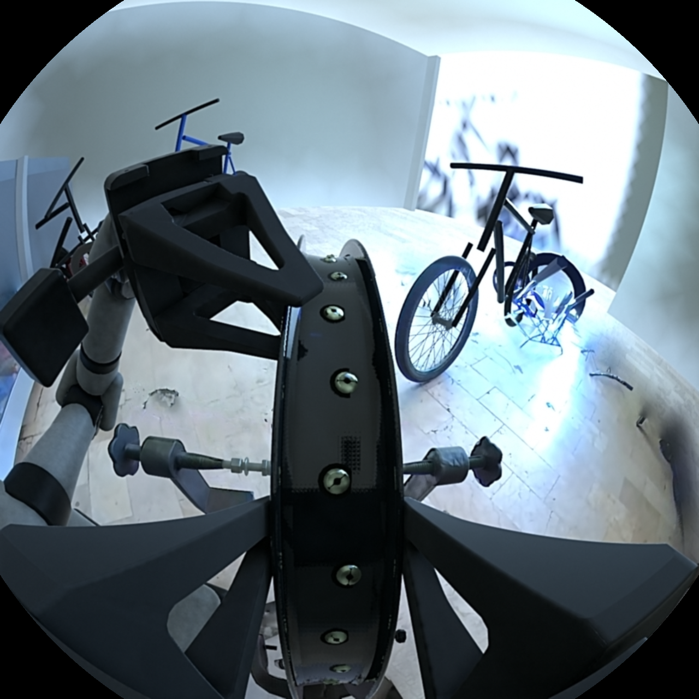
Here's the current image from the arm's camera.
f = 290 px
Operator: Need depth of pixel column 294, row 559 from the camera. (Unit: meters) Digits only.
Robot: 0.073
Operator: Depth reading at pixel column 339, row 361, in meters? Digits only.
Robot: 0.106
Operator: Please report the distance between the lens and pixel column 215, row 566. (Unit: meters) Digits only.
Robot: 0.037
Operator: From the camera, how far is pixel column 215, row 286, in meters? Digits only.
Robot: 0.137
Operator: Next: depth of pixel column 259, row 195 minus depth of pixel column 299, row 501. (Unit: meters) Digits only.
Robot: 0.031
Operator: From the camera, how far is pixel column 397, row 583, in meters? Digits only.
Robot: 0.063
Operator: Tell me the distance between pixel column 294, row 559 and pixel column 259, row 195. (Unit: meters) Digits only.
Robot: 0.142
